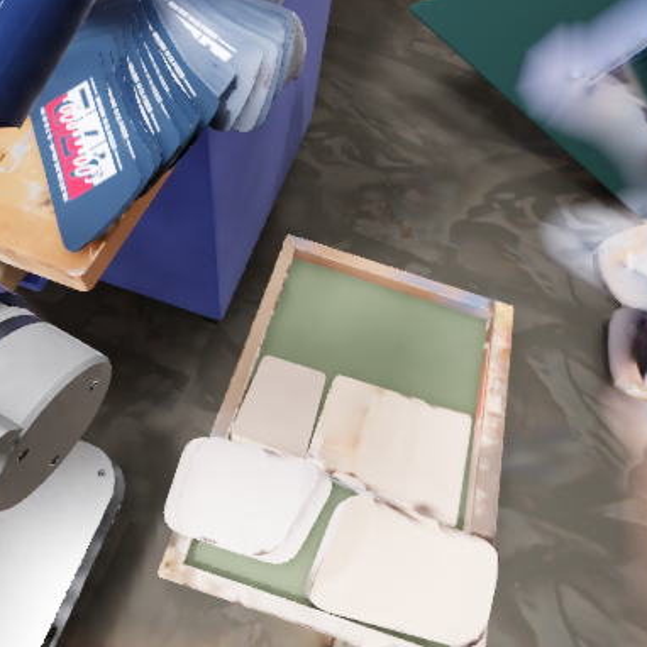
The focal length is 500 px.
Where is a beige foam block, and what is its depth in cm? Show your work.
Location: (403, 463)
Edges: (318, 423), (463, 471)
Span in the image = √((463 − 318)² + (471 − 423)²) = 153 px
Actual span ≈ 20.1 cm
Depth = focal length × actual span / span in the image = 500 × 20.1 / 153 = 65.7 cm
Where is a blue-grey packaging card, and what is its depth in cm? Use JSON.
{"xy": [248, 122], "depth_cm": 49.7}
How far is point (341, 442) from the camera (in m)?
0.653
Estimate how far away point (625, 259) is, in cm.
149.4
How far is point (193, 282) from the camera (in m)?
1.168
